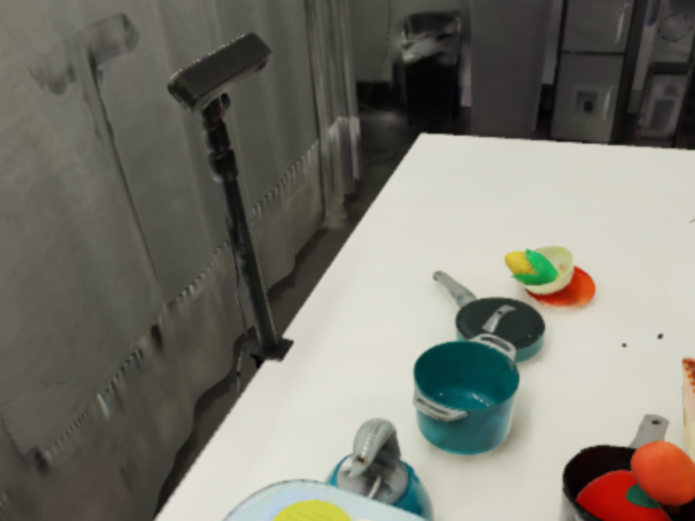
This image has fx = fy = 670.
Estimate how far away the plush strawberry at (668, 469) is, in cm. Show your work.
Physical size: about 4.9 cm
Edge pixels: (645, 493), (685, 453)
Size in pixels = sqrt((685 - 645)^2 + (493 - 453)^2) = 57 px
Distance from the camera = focal length * physical size / size in pixels = 670 * 4.9 / 57 = 57.6 cm
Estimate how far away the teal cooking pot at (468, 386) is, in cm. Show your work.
Physical size: about 13.5 cm
Edge pixels: (466, 340), (466, 454)
Size in pixels = 454 - 340 = 114 px
Distance from the camera = focal length * physical size / size in pixels = 670 * 13.5 / 114 = 79.3 cm
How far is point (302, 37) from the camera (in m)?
2.137
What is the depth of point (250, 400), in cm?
88.4
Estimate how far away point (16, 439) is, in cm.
117.9
